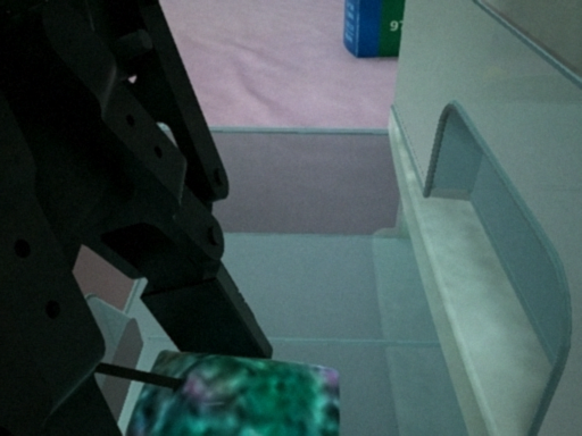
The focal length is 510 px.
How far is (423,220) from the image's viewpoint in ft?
0.42

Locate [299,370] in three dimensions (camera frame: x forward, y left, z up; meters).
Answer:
(0.129, -0.002, -0.039)

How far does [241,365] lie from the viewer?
122 mm

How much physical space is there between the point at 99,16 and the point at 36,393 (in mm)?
86

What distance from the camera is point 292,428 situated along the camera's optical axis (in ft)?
0.38

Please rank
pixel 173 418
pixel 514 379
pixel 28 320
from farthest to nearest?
1. pixel 173 418
2. pixel 514 379
3. pixel 28 320

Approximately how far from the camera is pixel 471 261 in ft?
0.38

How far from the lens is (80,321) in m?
0.07

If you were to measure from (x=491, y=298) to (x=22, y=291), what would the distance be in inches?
3.39

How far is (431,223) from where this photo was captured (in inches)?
5.01

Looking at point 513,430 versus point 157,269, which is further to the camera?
point 157,269

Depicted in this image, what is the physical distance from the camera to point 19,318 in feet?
0.20

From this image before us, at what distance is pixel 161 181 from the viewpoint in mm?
100

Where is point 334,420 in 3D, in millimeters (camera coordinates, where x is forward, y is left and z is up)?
(125, -11, -50)

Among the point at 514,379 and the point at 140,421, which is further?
the point at 140,421

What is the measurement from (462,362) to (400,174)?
0.07 meters

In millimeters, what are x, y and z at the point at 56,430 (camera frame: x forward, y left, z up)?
(70, 32, -29)

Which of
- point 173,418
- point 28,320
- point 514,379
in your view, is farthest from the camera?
point 173,418

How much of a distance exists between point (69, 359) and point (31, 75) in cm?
4.4

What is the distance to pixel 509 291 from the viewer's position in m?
0.11

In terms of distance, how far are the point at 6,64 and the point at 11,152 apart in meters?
0.02

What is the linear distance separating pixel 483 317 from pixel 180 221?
6.6 centimetres

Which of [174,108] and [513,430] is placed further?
[174,108]
